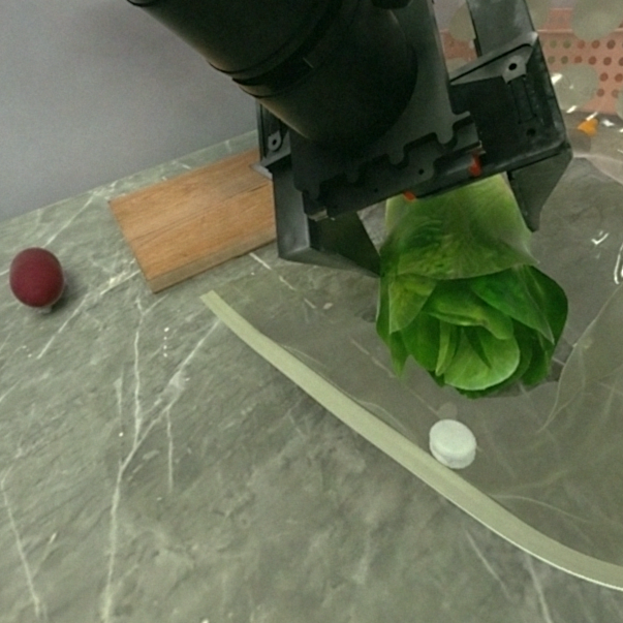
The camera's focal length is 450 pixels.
(1) What depth would a depth sensor at the camera report for the point at (162, 263) in meters?
Solution: ~0.402 m
(2) What is the distance between the camera and the dark red fake food at pixel (40, 268) in meters?
Solution: ~0.389 m
(3) Check which of the point at (398, 544) and the board at pixel (220, 221) is farther from the camera.
Solution: the board at pixel (220, 221)
(4) In the actual world, the point at (242, 491) is how far from the board at pixel (220, 221) in meters?
Solution: ~0.283 m
(5) How much distance separates the camera from the point at (242, 491) in meters?
Solution: ~0.239 m
(6) I'd like the distance from the camera to the point at (386, 219). Answer in meters.
Solution: ~0.301 m
(7) Estimate the distance between the camera and the point at (224, 416). Answer in meters.
Solution: ~0.279 m
(8) Tell me the distance from the camera to the point at (72, 374). Answer in meters.
Solution: ~0.333 m
